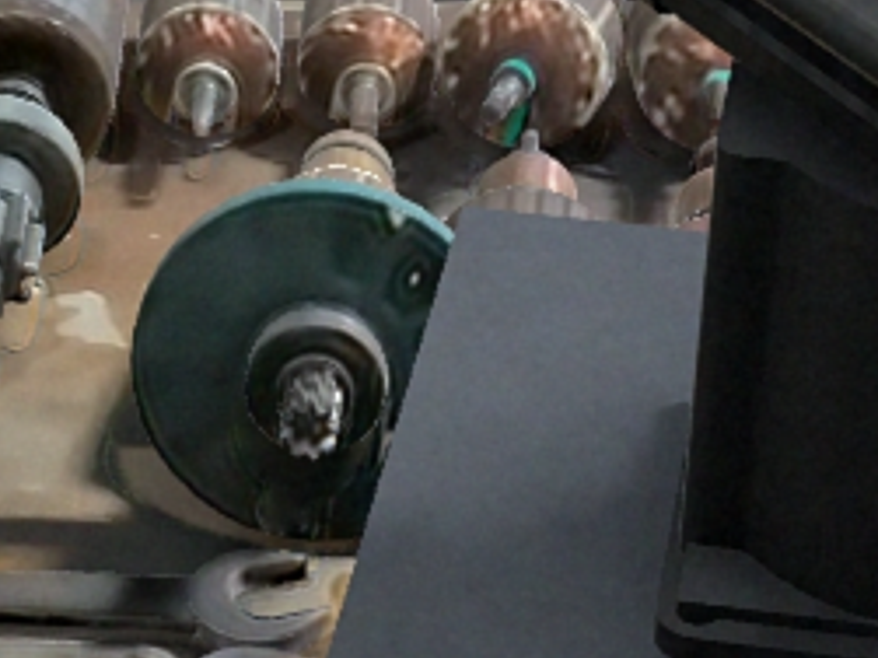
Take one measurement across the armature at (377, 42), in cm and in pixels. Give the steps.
Actual size ≈ 3.5 cm
Endpoints: (298, 42), (437, 42)
Size in pixels = 437 − 298 = 139 px
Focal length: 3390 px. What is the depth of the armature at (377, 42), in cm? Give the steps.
Depth = focal length × actual size / size in pixels = 3390 × 3.5 / 139 = 85.4 cm
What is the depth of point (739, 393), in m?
0.40
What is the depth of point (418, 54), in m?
0.86
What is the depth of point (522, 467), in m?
0.44
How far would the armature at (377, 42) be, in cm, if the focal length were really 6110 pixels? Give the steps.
Depth = focal length × actual size / size in pixels = 6110 × 3.5 / 139 = 153.8 cm
